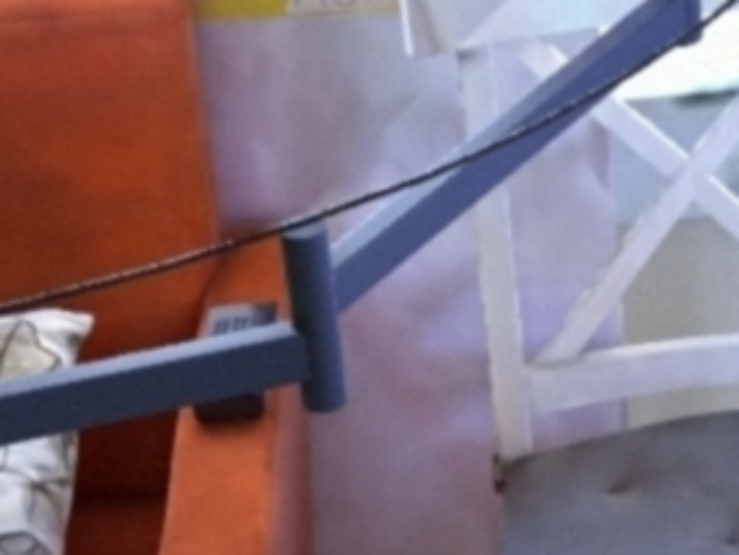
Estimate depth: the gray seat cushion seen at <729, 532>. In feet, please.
8.3 feet.

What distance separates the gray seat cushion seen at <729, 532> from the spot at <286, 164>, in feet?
1.7 feet.

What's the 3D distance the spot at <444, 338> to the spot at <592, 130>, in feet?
0.8 feet.

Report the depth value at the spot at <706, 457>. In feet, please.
8.6 feet.

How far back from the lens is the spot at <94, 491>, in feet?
8.8 feet.

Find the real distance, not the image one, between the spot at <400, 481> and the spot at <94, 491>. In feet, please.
1.1 feet.

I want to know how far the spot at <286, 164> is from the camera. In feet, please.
9.1 feet.

